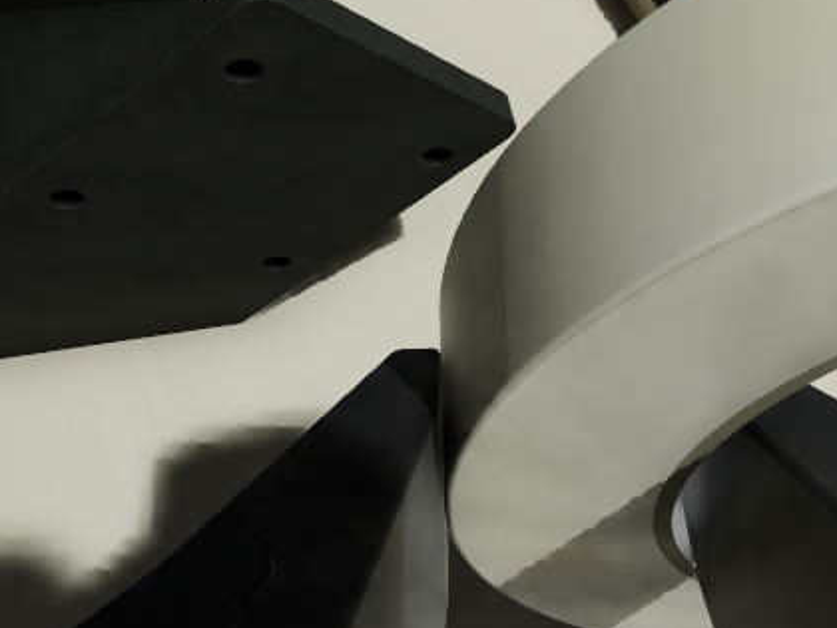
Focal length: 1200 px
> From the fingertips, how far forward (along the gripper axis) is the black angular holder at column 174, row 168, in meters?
About 0.074 meters, forward only.
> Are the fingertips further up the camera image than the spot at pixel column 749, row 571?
Yes.
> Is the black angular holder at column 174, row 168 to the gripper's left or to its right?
Pretty sure it's left.
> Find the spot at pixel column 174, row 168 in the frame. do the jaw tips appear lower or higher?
In the frame, the jaw tips appear lower than the spot at pixel column 174, row 168.
